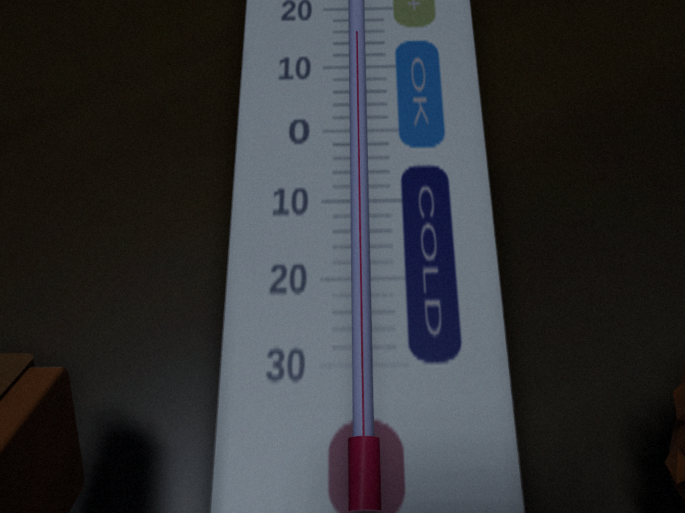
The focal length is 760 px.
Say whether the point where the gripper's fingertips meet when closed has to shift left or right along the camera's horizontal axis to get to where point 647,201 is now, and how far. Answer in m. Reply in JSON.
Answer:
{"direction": "right", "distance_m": 0.037}

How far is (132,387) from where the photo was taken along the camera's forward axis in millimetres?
88

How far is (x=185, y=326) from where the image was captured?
0.091 metres

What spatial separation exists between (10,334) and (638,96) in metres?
0.088

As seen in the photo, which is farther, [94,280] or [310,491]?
[94,280]

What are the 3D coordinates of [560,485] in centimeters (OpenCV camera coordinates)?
(2.4, 2.5, 8.2)

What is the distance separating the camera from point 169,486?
8.3 cm

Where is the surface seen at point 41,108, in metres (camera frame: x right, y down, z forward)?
(-0.042, -0.021, 0.106)

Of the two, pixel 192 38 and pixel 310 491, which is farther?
pixel 192 38

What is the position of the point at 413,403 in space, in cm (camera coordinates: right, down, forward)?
(0.7, 1.5, 7.7)

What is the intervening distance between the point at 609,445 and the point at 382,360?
0.090 feet

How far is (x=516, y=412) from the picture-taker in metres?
0.085

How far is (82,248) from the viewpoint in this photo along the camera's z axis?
0.315 ft

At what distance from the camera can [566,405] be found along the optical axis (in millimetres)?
86

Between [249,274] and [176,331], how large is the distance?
1.4 cm

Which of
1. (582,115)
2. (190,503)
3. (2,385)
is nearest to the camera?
(2,385)

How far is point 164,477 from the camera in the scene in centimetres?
8.3

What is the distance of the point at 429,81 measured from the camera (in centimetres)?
9.6

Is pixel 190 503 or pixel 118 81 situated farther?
pixel 118 81

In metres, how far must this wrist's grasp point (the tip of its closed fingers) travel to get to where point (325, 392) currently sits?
0.012

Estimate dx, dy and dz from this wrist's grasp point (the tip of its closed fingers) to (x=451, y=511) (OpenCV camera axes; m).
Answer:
(0.008, 0.010, 0.006)

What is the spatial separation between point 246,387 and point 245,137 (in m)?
0.032

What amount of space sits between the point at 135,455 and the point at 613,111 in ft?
0.250

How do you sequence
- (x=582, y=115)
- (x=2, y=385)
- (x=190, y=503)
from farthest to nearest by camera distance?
(x=582, y=115) → (x=190, y=503) → (x=2, y=385)

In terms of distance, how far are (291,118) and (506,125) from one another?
30 millimetres

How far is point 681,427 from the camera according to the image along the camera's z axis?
0.213 ft
